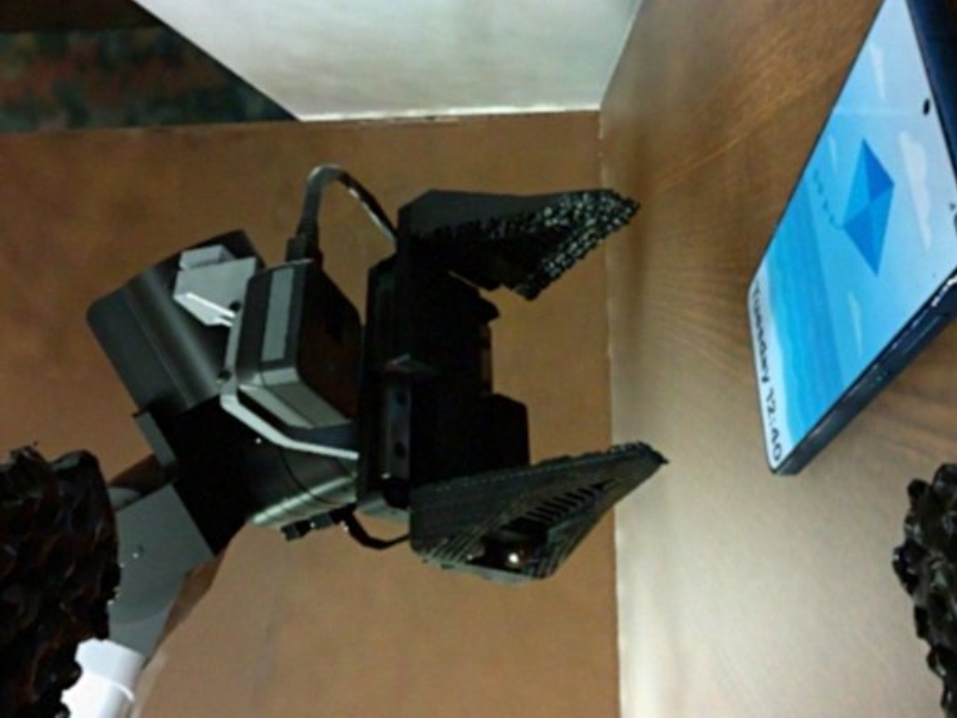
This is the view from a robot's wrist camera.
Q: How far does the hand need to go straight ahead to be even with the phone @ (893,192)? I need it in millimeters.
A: approximately 100mm
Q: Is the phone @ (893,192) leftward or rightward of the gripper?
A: right
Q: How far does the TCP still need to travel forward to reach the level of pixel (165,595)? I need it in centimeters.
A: approximately 15.5cm
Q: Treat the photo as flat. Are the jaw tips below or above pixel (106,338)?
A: below
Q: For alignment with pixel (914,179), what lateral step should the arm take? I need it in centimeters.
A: 8.2cm right
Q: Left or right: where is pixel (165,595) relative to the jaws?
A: left
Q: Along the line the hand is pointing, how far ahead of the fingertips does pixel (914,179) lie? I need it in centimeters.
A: approximately 9.2cm
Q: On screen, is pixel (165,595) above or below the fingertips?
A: below
